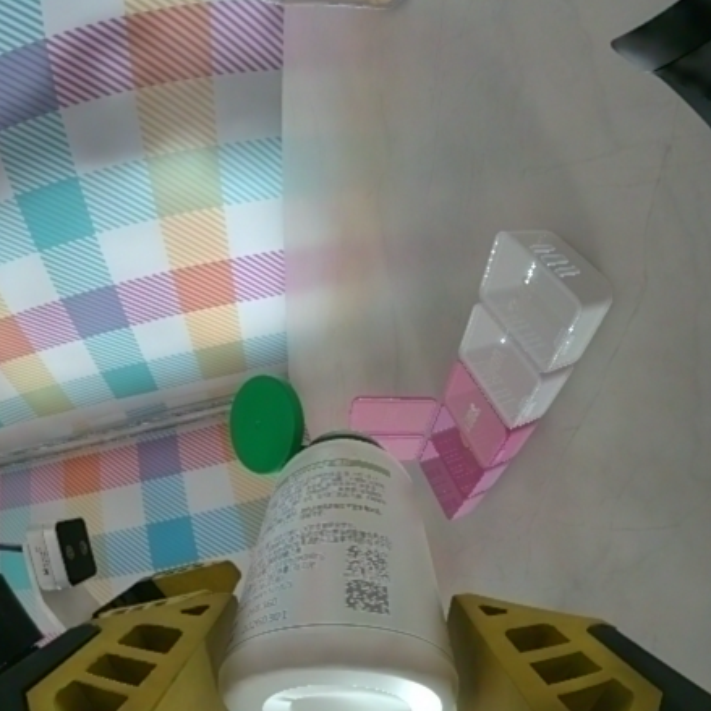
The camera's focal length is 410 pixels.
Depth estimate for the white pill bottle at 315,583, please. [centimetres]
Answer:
7.0cm.
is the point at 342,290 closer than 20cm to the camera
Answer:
No.
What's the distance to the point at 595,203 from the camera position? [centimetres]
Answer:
10.4cm.
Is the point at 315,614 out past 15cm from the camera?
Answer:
No.
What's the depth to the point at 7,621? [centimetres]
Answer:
16.0cm.
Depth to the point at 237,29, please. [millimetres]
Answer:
328mm.
